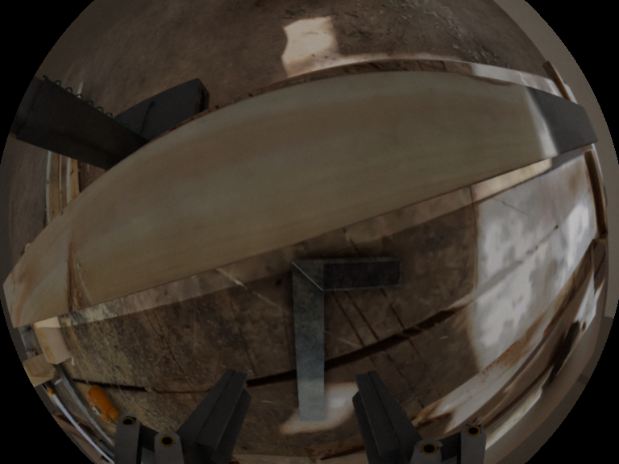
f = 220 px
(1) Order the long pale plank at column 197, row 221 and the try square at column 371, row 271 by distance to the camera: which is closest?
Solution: the long pale plank
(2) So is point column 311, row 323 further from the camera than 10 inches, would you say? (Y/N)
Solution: N
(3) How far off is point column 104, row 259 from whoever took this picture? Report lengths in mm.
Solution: 114 millimeters
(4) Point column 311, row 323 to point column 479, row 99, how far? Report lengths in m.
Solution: 0.259 meters
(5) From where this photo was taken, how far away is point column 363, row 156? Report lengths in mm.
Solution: 121 millimeters
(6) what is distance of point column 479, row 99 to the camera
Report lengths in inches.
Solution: 5.0 inches
